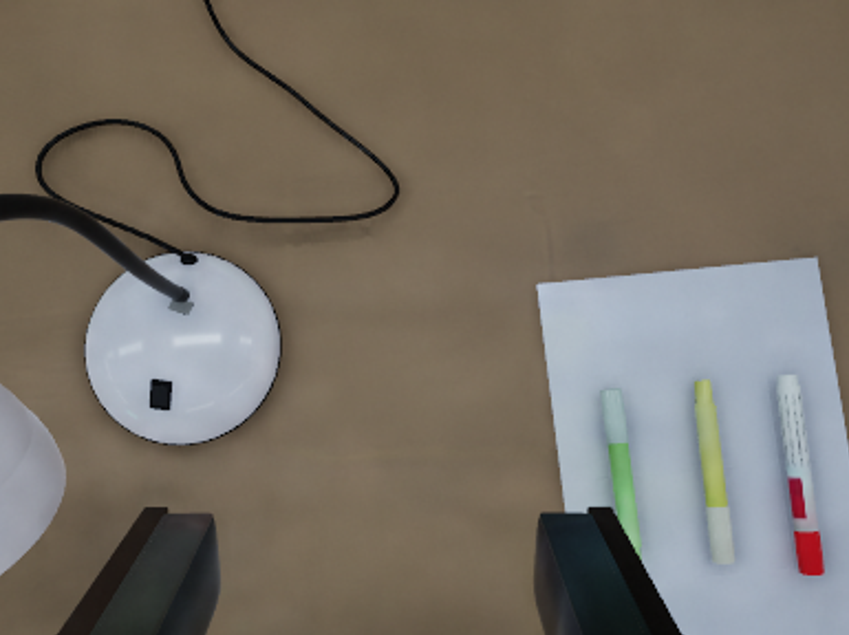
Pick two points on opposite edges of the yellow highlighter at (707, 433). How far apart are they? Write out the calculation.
Physical size ≈ 9.0 cm
Edge pixels: (701, 379), (717, 506)
Apparent size = √((717 - 701)² + (506 - 379)²) = 128 px
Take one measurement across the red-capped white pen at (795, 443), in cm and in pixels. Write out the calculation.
Physical size ≈ 11.0 cm
Edge pixels: (787, 374), (806, 530)
Apparent size = √((806 - 787)² + (530 - 374)²) = 157 px
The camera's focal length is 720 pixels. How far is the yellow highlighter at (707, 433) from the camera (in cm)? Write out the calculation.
Depth = focal length × physical size / apparent size = 720 × 9.0 / 128 = 50.6 cm
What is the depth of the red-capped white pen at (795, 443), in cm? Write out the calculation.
Depth = focal length × physical size / apparent size = 720 × 11.0 / 157 = 50.4 cm
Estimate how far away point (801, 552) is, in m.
0.50
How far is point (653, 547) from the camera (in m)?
0.52
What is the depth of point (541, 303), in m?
0.53
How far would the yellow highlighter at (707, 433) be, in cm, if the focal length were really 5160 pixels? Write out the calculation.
Depth = focal length × physical size / apparent size = 5160 × 9.0 / 128 = 362.8 cm
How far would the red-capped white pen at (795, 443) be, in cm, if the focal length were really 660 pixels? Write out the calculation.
Depth = focal length × physical size / apparent size = 660 × 11.0 / 157 = 46.2 cm
